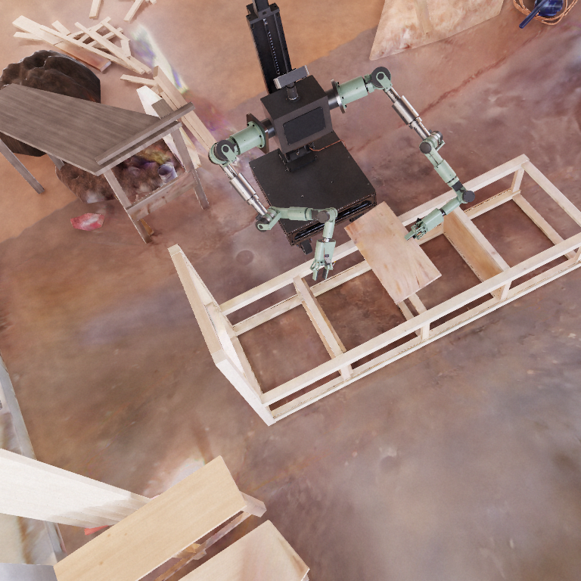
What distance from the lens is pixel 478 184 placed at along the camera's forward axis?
2860 millimetres

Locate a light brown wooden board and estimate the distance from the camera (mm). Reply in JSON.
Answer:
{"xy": [408, 268], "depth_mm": 2591}

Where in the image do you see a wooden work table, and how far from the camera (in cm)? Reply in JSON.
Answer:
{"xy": [41, 114], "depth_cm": 304.8}

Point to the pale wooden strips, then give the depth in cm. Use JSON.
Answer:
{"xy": [171, 89], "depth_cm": 273.8}

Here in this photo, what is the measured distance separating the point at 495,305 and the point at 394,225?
68.4cm

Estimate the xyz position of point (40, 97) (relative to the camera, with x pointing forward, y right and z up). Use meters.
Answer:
(3.126, -1.452, 1.122)

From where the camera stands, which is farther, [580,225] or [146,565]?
[580,225]

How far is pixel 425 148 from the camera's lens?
100.63 inches

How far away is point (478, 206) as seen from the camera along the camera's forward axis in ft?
10.16

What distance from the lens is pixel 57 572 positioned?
2107 mm

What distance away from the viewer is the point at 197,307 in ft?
6.95

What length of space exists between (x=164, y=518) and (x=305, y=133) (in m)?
1.80

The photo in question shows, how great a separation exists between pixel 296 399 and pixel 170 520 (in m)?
0.88

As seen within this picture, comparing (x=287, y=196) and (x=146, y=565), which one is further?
(x=287, y=196)

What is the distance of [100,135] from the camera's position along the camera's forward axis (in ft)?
9.43

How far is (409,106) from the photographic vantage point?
254.6 centimetres

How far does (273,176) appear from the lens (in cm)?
305.4

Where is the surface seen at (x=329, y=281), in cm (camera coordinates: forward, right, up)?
(304.5, 22.0, 5.4)

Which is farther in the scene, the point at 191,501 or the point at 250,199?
the point at 250,199

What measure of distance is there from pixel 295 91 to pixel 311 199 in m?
0.65
